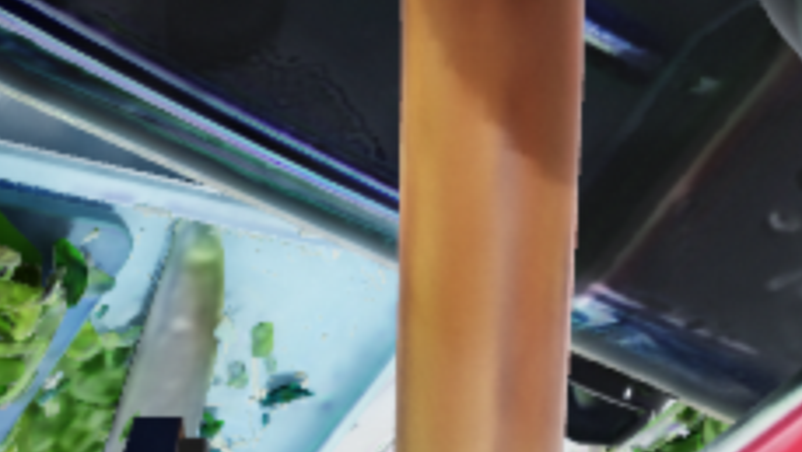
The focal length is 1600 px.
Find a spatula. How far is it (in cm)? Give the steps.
Position in the image: (474, 68)
Endpoints: (402, 104), (580, 106)
Apparent span = sqrt((580 - 402)^2 + (106 - 104)^2) = 178 px
Physical span: about 1.6 cm
Distance from the camera = focal length * physical span / apparent span = 1600 * 1.6 / 178 = 14.4 cm
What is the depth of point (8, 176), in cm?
41.2
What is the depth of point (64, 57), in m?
0.271
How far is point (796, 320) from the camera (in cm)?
42.9
